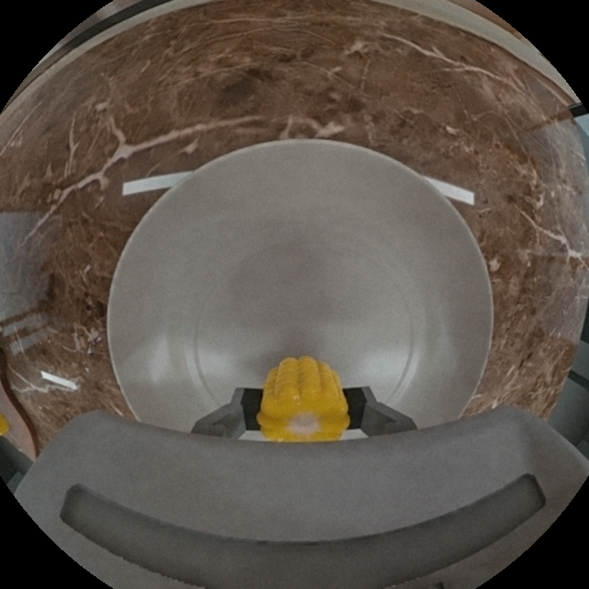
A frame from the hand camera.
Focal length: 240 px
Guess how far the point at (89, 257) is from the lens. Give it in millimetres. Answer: 137 millimetres
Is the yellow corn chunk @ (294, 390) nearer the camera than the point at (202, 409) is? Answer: yes
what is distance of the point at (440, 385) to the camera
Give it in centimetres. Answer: 14.8 centimetres
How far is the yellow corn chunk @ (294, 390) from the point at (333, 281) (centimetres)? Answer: 7.0 centimetres
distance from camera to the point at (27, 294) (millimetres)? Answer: 139 millimetres
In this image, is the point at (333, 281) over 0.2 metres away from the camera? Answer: no
